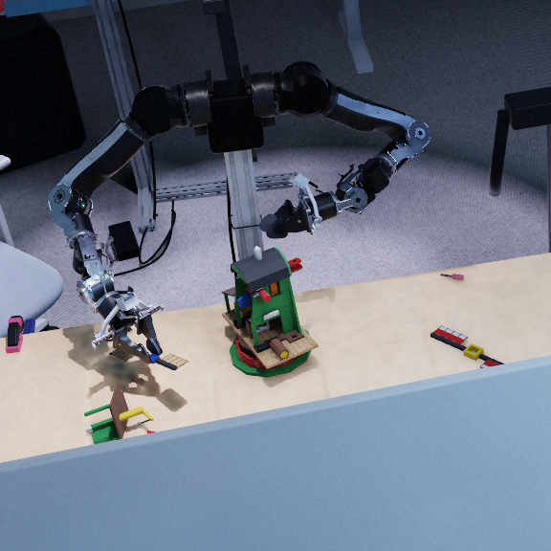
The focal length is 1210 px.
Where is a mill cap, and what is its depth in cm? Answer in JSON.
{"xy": [271, 270], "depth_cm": 240.2}
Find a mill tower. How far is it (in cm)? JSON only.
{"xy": [282, 299], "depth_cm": 244.4}
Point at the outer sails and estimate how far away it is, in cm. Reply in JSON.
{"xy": [442, 334], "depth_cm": 252.6}
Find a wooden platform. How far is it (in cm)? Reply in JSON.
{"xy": [273, 347], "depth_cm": 244.2}
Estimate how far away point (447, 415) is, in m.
1.764
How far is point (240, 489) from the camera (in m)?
1.773
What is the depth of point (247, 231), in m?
2.753
